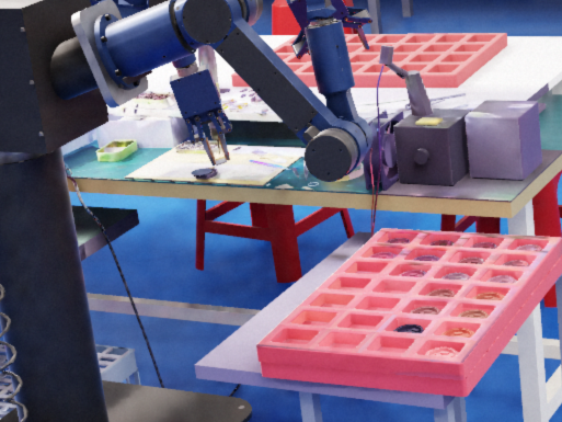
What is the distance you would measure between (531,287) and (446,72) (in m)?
0.787

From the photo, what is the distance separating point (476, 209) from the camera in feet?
9.660

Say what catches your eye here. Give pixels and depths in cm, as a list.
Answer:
- red tray (367,294): 272.5 cm
- black box (436,151): 300.3 cm

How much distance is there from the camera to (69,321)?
280.3 cm

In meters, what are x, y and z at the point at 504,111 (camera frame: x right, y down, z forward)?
(0.419, -0.187, 3.001)

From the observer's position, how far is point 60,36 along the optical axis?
2624 mm

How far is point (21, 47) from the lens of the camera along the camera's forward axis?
8.395 ft

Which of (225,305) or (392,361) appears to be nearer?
(392,361)

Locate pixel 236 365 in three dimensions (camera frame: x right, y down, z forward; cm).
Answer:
(-7.4, 25.6, 265.6)

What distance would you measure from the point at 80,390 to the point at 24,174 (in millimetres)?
413

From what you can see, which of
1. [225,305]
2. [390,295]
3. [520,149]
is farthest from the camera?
[225,305]

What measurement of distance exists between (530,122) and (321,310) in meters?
0.614

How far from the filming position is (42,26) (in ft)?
8.463

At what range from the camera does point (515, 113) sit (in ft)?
9.775

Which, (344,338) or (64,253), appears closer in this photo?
(344,338)

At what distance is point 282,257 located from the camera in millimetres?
4654

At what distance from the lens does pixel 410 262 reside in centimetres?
284.0

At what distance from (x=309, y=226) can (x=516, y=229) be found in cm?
160.7
